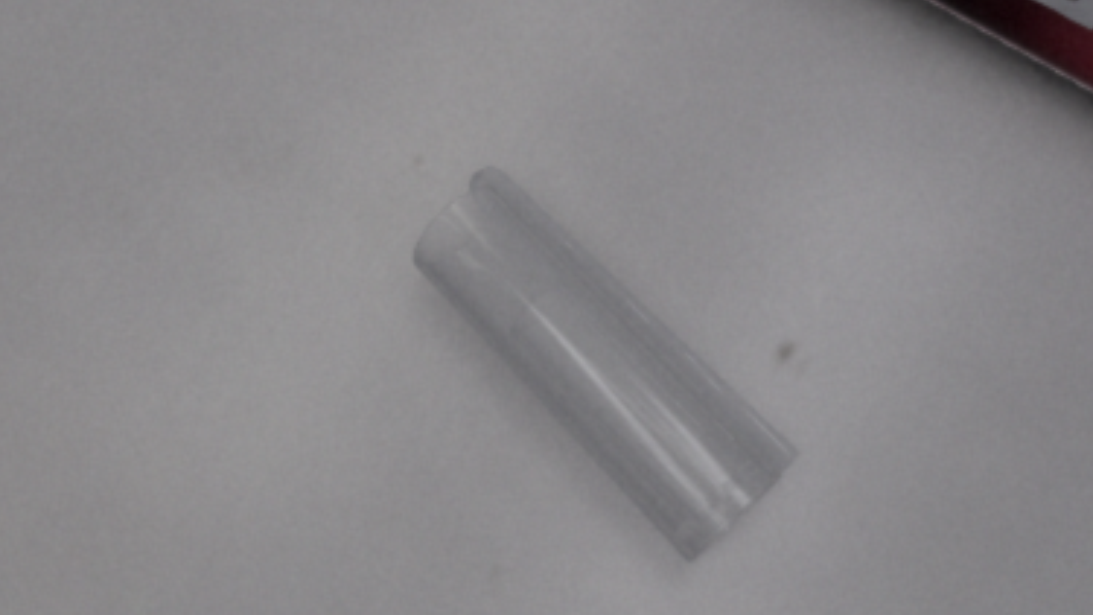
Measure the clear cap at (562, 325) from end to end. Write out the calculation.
Real span ≈ 3.9 cm
Opposite edges: (444, 207), (747, 509)
Span in pixels = √((747 − 444)² + (509 − 207)²) = 428 px
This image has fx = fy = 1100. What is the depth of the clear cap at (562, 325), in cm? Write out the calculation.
Distance = focal length × real span ÷ span in pixels = 1100 × 3.9 ÷ 428 = 10.0 cm
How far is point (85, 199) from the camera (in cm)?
12.5
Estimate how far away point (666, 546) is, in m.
0.105
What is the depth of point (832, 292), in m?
0.116
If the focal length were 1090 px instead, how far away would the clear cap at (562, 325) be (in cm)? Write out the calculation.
Distance = focal length × real span ÷ span in pixels = 1090 × 3.9 ÷ 428 = 9.9 cm
